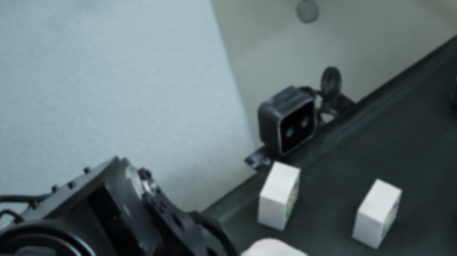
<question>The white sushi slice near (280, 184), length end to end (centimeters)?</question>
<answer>5.0 cm.</answer>
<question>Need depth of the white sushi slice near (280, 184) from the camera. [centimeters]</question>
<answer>69.6 cm.</answer>
